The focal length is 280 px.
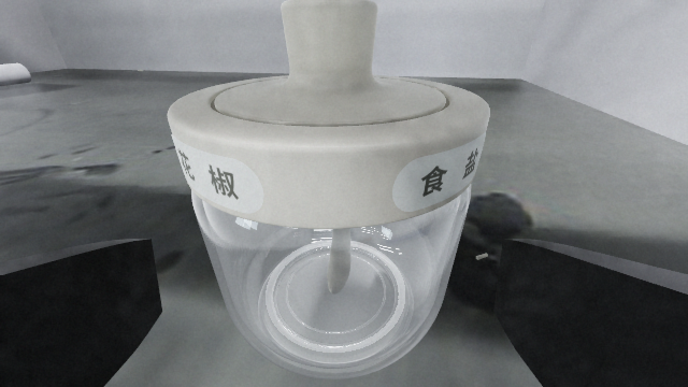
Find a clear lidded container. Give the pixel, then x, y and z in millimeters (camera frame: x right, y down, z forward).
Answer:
(338,243), at (-1, 9, 51)

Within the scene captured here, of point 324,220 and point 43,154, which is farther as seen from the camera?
point 43,154

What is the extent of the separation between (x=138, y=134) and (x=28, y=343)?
316mm

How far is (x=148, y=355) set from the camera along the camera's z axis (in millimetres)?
95

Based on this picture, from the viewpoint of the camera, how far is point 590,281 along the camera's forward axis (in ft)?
0.148

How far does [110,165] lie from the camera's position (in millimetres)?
229

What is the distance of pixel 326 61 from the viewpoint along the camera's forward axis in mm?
62

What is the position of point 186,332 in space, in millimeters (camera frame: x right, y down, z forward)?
(-58, 51, 102)

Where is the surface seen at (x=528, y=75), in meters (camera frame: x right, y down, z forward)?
(0.394, -0.252, 0.594)

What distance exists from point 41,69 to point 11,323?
1.098 meters

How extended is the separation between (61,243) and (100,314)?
0.135 m

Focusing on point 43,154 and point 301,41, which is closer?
point 301,41

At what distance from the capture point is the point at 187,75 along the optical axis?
67.4 centimetres

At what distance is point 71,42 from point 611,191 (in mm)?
1169

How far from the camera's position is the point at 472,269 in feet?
0.424

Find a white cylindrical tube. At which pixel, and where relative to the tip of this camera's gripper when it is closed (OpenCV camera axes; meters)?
(22, 74), offset (-0.646, -0.261, 0.490)

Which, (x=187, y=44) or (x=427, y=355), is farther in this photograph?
(x=187, y=44)

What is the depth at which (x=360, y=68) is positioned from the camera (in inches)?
2.56

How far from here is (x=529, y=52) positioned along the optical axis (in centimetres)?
59.8
